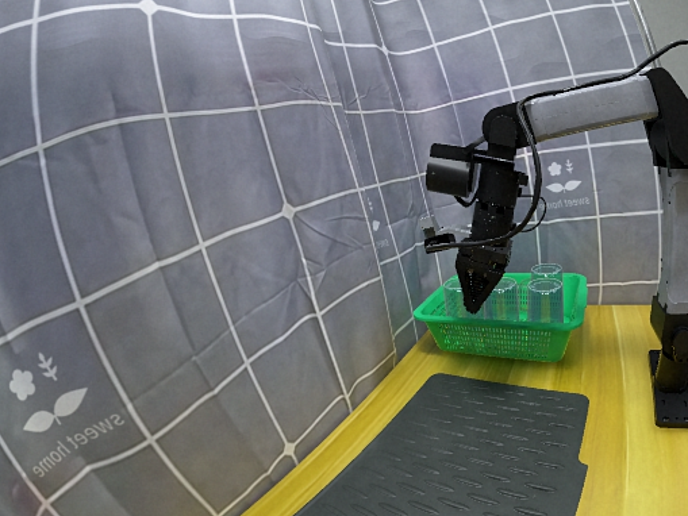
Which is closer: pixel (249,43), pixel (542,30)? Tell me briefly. Looks like pixel (249,43).
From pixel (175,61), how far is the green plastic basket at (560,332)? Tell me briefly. Just about 70.9 centimetres.
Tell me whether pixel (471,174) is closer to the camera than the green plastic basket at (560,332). yes
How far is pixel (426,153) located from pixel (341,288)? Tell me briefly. Just about 46.5 centimetres.
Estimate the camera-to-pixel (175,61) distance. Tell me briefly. That's 34.4 centimetres.
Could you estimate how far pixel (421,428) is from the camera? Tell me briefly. Maybe 47.4 centimetres.
